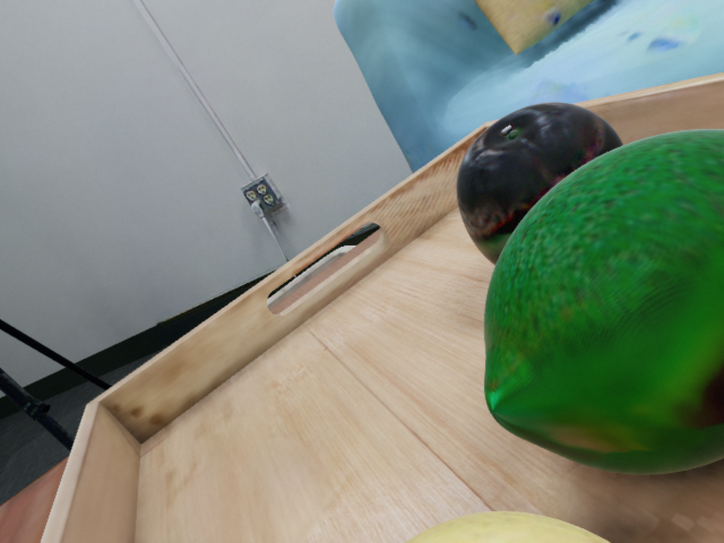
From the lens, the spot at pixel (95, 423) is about 0.223 m away.
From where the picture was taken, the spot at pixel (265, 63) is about 1.529 m away.
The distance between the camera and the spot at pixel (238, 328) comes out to 0.266 m.
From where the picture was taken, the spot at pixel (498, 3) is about 0.665 m away.
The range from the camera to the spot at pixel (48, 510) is 0.256 m.
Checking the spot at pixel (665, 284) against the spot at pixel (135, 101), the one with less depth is the spot at pixel (665, 284).
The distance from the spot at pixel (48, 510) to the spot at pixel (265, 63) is 1.502 m.
